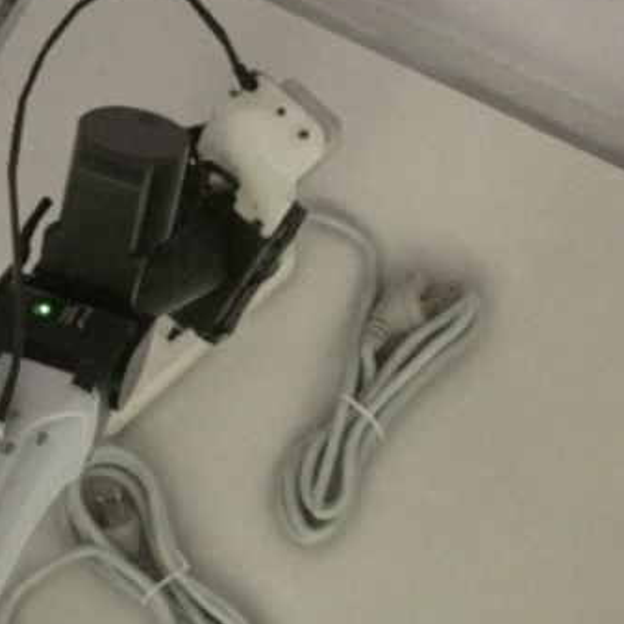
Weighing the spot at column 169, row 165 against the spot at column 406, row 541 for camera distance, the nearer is the spot at column 169, row 165.
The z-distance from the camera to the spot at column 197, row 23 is 1.9 metres.
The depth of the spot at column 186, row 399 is 1.8 metres.
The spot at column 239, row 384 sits 1.8 metres from the camera.
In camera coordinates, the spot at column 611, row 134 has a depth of 1.9 metres.
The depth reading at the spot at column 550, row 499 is 1.8 metres.
